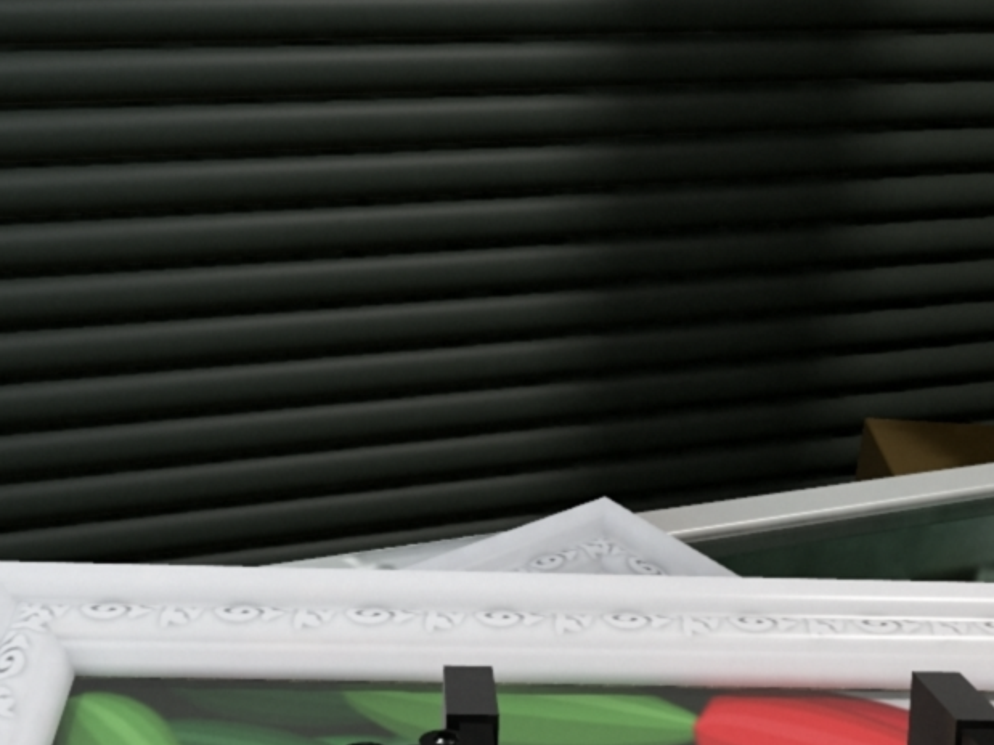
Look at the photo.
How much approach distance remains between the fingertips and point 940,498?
Looks like 31cm.
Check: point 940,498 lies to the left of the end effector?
nope
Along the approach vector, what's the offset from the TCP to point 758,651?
13cm more.
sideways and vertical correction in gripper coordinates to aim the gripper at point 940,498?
Go 15cm right and 5cm down.
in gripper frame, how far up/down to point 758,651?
It's 4cm down in the gripper's frame.
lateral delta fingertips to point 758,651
4cm right, approximately.
